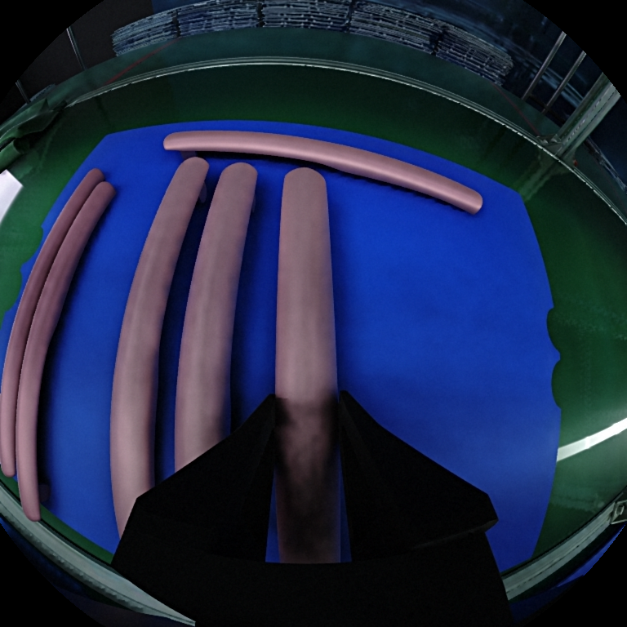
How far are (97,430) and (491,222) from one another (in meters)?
0.332

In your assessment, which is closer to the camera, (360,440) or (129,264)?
(360,440)

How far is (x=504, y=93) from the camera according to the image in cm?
41.2

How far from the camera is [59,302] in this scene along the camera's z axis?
0.117 metres

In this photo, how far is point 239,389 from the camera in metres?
0.125

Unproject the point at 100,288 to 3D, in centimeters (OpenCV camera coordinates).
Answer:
(-14.4, -1.7, 13.3)

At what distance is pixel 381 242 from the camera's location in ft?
0.526

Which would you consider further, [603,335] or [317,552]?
[603,335]

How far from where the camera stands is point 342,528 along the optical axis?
10.4 cm

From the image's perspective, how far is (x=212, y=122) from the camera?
0.638ft

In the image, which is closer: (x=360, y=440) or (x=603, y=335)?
(x=360, y=440)

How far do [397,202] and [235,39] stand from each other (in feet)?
2.089

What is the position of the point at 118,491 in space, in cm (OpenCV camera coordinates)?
(-10.1, 9.3, 8.5)

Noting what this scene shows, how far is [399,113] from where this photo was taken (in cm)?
23.6

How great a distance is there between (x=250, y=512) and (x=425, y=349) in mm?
122

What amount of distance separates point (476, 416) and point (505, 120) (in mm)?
541

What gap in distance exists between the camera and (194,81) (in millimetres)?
243
